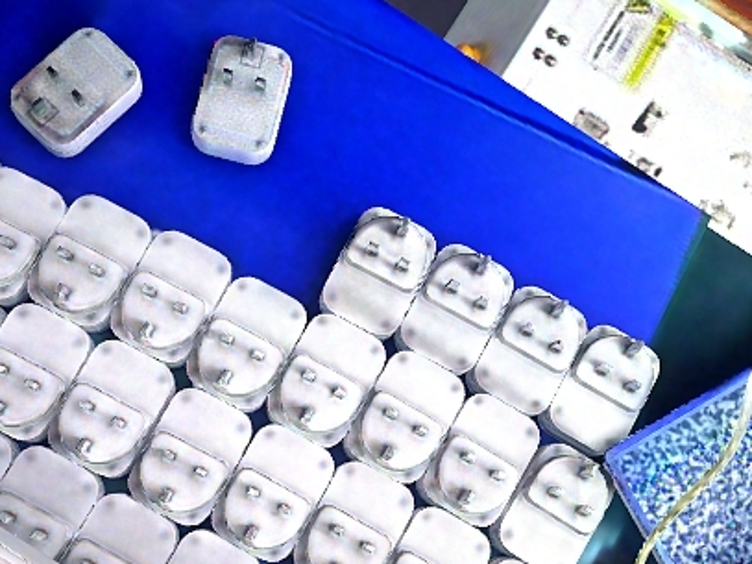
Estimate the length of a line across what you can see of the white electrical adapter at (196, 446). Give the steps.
Real size ≈ 8.0 cm
Edge pixels: (159, 513), (221, 401)
Size in pixels = √((221 − 159)² + (513 − 401)²) = 128 px
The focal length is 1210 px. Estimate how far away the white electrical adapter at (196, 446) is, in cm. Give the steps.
Depth = focal length × real size / size in pixels = 1210 × 8.0 / 128 = 75.6 cm
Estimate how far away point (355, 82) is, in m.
0.856
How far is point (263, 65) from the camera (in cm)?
81.6
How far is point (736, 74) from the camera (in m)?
0.932
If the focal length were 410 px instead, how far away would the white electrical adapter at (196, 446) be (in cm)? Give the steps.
Depth = focal length × real size / size in pixels = 410 × 8.0 / 128 = 25.6 cm
